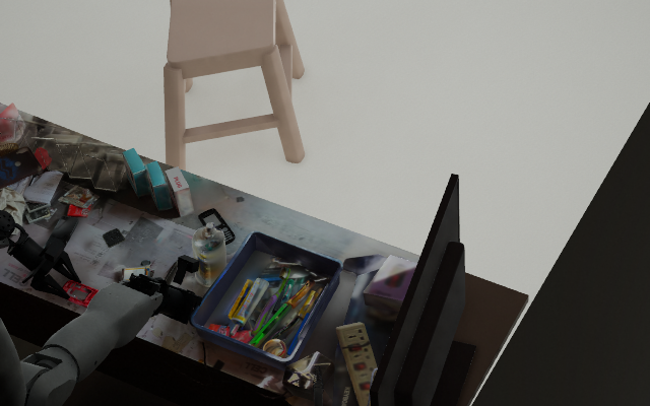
### Check which of the stool at (197, 53) and the television at (440, 276) is farther from the camera.
The stool

### Depth ordering question: the spot at (16, 366) in front of the blue tray at (248, 261) relative to the camera? True or false?
True

### Find the depth of the foil sachet at (81, 200).
411cm

### The spot at (57, 319) farther than the spot at (68, 268) by?
74cm

### Depth estimate for the spot at (264, 7), please.
503cm

### How far apart are the television at (440, 276) and the foil sachet at (81, 200) in real space, point to point?
97cm

### At what distance from the camera does the spot at (9, 350) appear?
314cm

### How far does the camera sit from the spot at (293, 380)?
370cm

